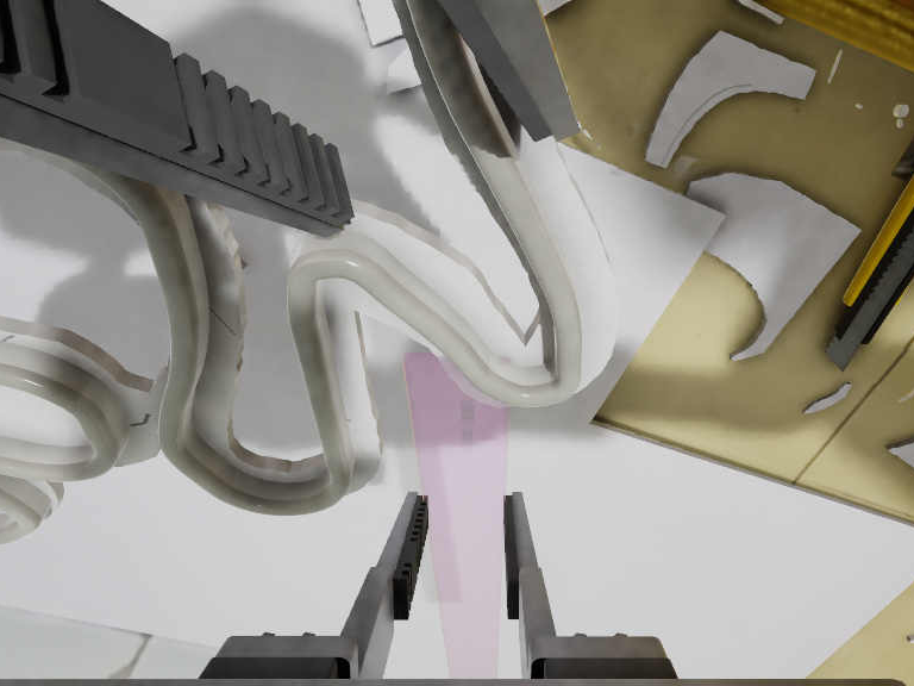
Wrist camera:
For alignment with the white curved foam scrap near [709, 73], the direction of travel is right.
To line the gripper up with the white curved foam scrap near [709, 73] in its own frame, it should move 0.112 meters right and 0.172 meters up.
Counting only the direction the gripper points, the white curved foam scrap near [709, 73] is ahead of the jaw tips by 0.098 meters.
